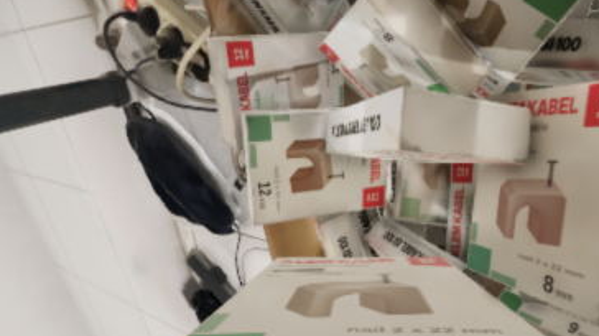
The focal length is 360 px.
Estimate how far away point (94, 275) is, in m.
1.206
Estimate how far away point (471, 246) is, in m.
0.186
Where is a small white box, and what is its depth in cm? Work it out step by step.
Pixel: (571, 234)
Opposite edges: (547, 302), (577, 84)
Span in the image = sqrt((577 - 547)^2 + (302 - 84)^2) = 220 px
Actual span: about 9.0 cm
Depth = focal length * actual span / span in the image = 360 * 9.0 / 220 = 14.7 cm
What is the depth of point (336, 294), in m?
0.089
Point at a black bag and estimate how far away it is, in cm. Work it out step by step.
Pixel: (170, 168)
Opposite edges: (130, 118), (221, 235)
Span in the image = sqrt((221 - 130)^2 + (235 - 118)^2) = 148 px
Actual span: about 23.6 cm
Depth = focal length * actual span / span in the image = 360 * 23.6 / 148 = 57.4 cm
